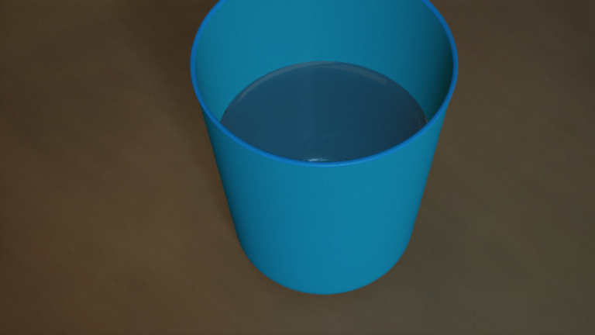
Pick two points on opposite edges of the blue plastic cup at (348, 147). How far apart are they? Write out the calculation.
Physical size ≈ 6.4 cm
Edges: (212, 147), (436, 147)
Apparent size = 436 - 212 = 224 px
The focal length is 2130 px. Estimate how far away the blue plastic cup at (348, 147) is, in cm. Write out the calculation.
Depth = focal length × physical size / apparent size = 2130 × 6.4 / 224 = 60.9 cm
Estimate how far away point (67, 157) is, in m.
0.697
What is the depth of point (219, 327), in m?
0.656
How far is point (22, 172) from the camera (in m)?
0.694
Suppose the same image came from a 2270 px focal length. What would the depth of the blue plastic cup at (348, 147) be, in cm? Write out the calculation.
Depth = focal length × physical size / apparent size = 2270 × 6.4 / 224 = 64.9 cm
